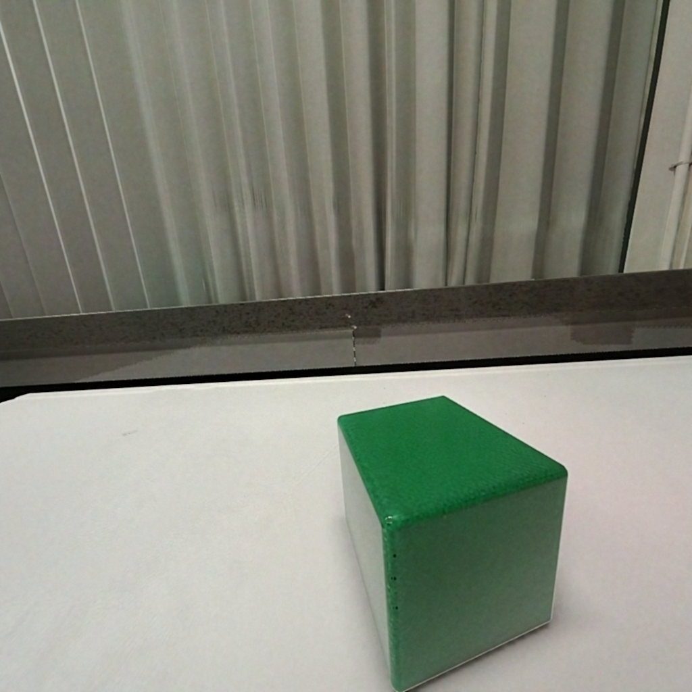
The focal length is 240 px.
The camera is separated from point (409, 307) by twenty-six centimetres.
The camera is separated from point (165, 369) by thirty-one centimetres.
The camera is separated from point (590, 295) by twenty-five centimetres.
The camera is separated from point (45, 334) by twenty-nine centimetres.
